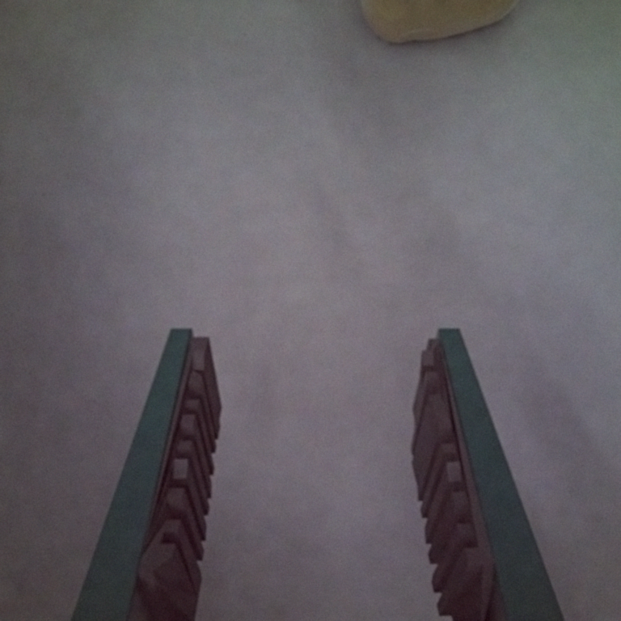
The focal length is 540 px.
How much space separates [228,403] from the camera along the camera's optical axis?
0.875 ft

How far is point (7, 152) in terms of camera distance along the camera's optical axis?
26.8 cm

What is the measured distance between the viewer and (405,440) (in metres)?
0.27

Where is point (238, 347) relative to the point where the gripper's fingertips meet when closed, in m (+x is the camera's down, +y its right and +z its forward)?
(0.006, -0.036, 0.157)

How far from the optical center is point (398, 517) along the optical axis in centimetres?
26.7

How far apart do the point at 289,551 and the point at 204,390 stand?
198 mm

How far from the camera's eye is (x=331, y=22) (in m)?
0.27

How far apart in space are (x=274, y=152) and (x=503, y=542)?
231mm

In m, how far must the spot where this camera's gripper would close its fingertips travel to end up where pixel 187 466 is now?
0.04

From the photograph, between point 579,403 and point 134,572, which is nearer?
point 134,572

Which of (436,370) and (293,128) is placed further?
(293,128)

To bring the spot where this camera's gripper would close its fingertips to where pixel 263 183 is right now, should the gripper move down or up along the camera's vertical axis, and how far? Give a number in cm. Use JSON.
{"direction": "up", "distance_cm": 7.6}

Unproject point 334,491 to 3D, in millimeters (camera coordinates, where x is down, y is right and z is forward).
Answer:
(90, 12, 267)

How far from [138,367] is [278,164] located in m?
0.12

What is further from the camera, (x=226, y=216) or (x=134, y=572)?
(x=226, y=216)

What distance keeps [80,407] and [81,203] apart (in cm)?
10.1

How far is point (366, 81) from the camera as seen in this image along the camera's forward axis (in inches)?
10.77

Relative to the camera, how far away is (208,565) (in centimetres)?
26.4

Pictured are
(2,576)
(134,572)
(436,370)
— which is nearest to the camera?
(134,572)

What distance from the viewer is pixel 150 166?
269mm

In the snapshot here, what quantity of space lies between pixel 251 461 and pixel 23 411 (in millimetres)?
115

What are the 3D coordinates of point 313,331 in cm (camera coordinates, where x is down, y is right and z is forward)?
(1.1, 0.1, 26.9)

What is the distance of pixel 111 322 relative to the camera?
0.27 m

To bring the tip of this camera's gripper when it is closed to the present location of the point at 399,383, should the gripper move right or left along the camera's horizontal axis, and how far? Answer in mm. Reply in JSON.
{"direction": "right", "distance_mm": 43}

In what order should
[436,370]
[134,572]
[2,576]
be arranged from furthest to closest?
[2,576]
[436,370]
[134,572]

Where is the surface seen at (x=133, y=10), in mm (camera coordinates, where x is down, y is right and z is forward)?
(-152, -89, 272)

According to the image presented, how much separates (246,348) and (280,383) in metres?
0.02
